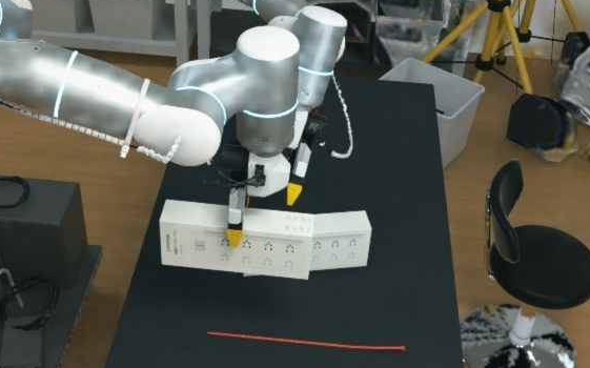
> Which has the lower depth value, the stool located at (543,254) or the long white box located at (195,247)? Answer in JSON.
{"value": "long white box"}
> Would you say the point at (290,308) lies more than 300 centimetres from where the camera is? Answer in JSON.
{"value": false}
> Is the point at (303,67) nearer than 400 centimetres to the camera or not? Answer in JSON.
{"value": true}
> Depth reading at the point at (455,126)? In centimeters, please. Answer in JSON.
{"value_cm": 325}
